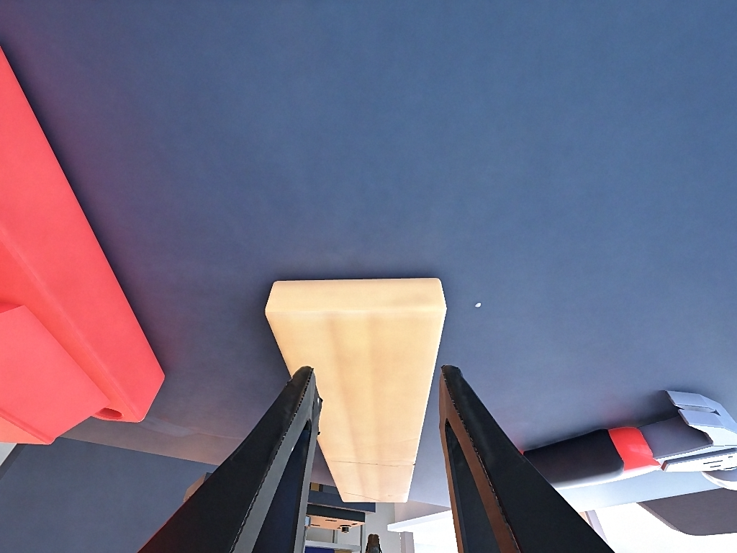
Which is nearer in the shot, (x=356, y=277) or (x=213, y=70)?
(x=213, y=70)

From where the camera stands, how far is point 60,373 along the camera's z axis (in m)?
0.113

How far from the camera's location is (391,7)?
66mm

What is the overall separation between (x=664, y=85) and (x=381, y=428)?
17.6 cm

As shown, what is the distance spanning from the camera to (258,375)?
0.172 m

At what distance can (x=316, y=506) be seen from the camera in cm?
36.8

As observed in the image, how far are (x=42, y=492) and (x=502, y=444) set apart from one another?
0.926 meters

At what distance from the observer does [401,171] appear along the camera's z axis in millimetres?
90

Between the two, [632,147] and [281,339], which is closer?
[632,147]

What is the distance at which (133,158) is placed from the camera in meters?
0.088

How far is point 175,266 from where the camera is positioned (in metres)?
0.117

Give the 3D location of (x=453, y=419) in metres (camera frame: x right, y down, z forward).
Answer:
(0.021, 0.036, 0.079)

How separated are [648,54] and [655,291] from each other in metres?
0.090

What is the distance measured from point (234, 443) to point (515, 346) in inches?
8.61

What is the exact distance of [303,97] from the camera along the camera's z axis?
7.7cm

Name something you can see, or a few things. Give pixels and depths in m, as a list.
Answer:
- light wooden plank [372, 333]: 0.115 m

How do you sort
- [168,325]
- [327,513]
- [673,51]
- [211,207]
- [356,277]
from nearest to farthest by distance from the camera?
[673,51], [211,207], [356,277], [168,325], [327,513]

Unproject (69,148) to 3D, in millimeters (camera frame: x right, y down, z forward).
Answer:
(-82, -35, 87)
